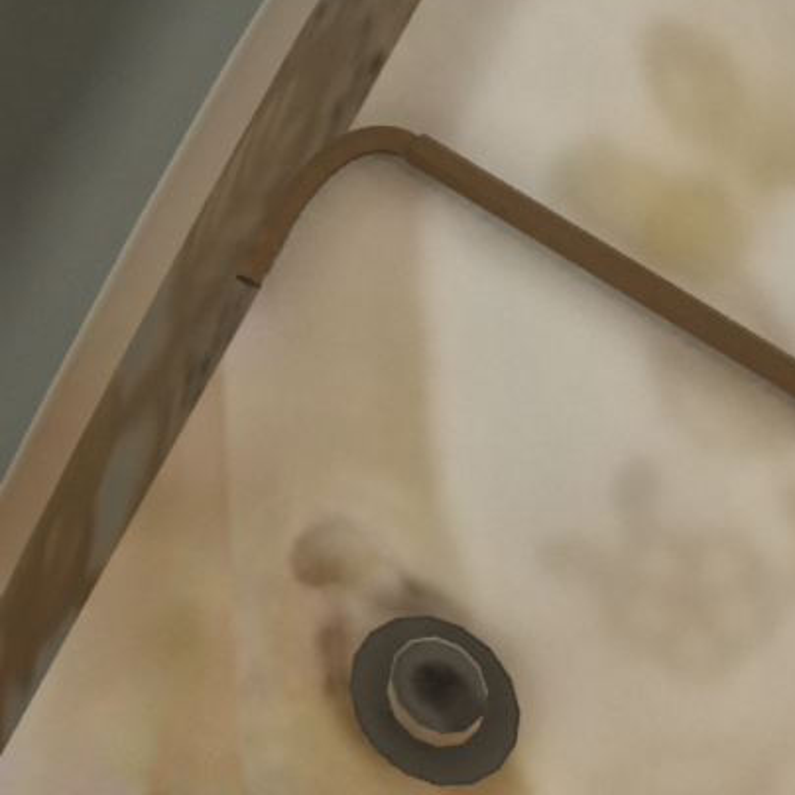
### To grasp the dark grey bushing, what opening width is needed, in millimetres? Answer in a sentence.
Side to side, the width of the dark grey bushing is about 17mm.

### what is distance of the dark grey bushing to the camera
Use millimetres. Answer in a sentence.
The photo places the dark grey bushing at a depth of 486mm.

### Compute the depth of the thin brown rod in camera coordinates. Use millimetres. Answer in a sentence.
Relative to the camera, the thin brown rod sits at a depth of 510mm.

